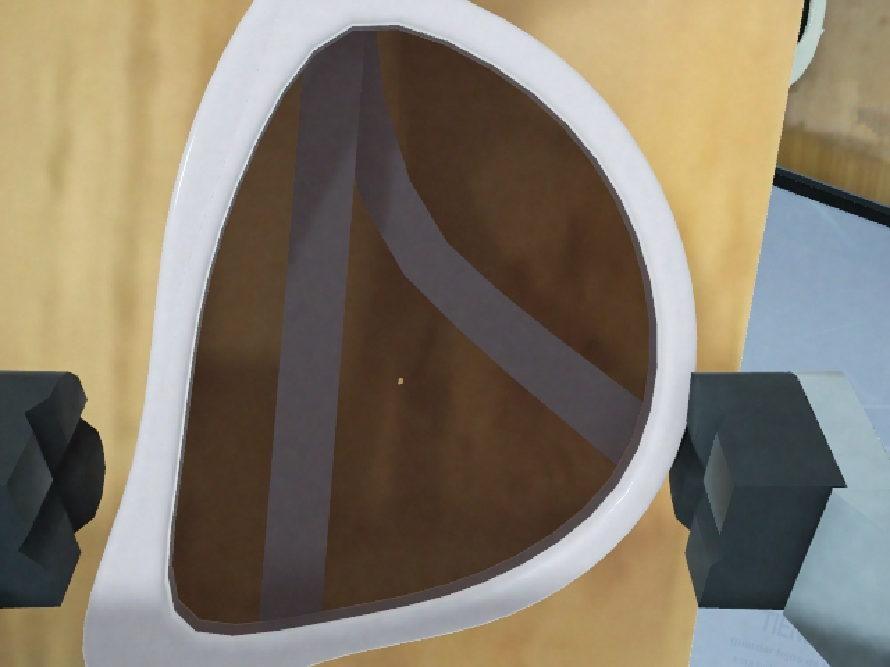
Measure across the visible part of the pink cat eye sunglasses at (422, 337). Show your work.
Physical span ≈ 6.5 cm
Edges: (358, 652), (490, 12)
Span in pixels = √((490 − 358)² + (652 − 12)²) = 653 px
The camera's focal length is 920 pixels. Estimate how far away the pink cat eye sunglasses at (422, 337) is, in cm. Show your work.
Depth = focal length × physical span / span in pixels = 920 × 6.5 / 653 = 9.2 cm
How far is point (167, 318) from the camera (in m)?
0.085
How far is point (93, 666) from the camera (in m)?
0.095
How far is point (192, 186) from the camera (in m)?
0.082
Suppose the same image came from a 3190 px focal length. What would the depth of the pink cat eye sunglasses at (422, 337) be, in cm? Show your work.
Depth = focal length × physical span / span in pixels = 3190 × 6.5 / 653 = 31.8 cm
